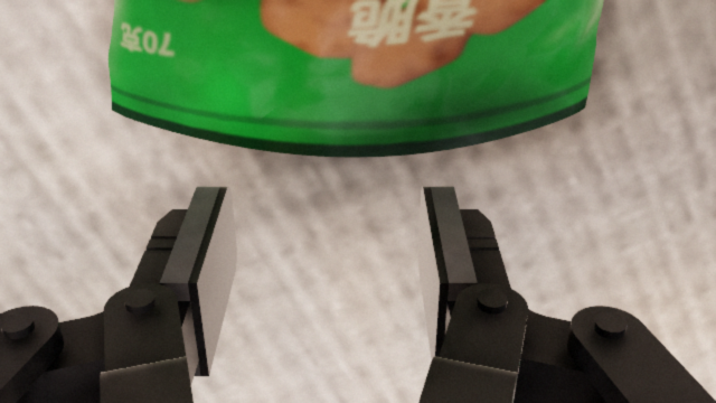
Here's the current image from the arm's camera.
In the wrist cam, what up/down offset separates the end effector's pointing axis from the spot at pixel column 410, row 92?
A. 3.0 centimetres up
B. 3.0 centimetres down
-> A
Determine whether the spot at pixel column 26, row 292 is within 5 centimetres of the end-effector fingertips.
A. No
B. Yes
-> A
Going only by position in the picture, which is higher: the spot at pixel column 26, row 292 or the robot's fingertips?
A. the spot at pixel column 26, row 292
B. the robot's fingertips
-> B
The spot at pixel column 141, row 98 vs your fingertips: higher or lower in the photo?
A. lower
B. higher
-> B
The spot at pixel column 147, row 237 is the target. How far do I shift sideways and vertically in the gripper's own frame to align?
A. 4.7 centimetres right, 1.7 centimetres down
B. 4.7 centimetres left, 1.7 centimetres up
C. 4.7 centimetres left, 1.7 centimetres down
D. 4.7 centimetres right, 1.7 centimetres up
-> C
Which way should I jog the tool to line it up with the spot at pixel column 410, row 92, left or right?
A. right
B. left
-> A
